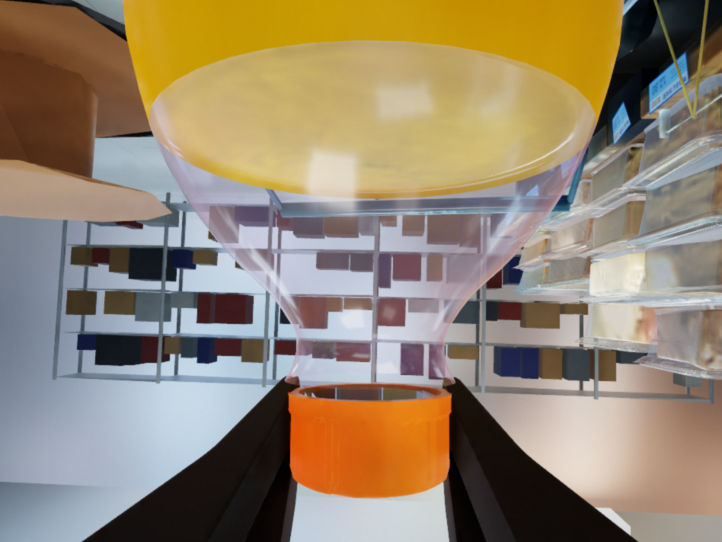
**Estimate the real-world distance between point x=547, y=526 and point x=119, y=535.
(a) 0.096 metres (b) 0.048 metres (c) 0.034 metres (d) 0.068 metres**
(b)

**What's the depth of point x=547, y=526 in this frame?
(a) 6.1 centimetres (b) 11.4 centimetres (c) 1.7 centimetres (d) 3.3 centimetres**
(a)

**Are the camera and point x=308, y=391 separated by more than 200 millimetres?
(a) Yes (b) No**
(b)

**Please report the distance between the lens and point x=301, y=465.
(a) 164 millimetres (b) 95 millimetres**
(b)

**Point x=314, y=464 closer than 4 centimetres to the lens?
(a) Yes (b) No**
(b)

